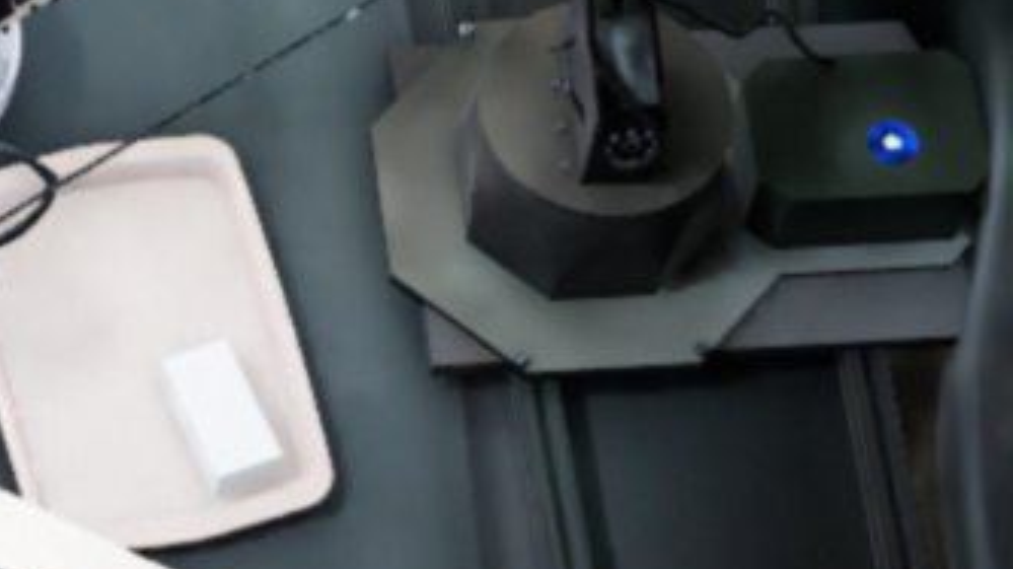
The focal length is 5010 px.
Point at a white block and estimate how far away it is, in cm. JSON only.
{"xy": [232, 427], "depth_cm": 241.2}
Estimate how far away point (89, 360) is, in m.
2.450
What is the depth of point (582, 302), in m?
2.443
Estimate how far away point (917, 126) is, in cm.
244.4
